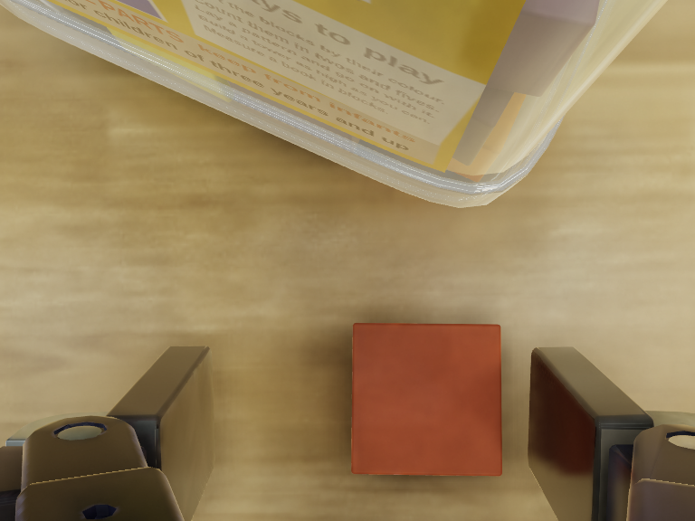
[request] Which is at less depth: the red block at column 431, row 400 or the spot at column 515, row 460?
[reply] That's the red block at column 431, row 400.
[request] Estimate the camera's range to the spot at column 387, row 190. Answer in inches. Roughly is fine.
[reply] About 6in from the camera.
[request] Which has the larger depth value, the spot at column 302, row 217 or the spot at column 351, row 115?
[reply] The spot at column 302, row 217 lies farther out.
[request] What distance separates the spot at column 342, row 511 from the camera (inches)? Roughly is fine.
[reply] 6in from the camera.
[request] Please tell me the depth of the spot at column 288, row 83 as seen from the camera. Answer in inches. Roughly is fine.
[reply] It's roughly 5in from the lens.
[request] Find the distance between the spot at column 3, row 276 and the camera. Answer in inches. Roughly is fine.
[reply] Its depth is about 6in.
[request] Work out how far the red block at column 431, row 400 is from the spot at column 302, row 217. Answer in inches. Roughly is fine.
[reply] Somewhere around 2in.
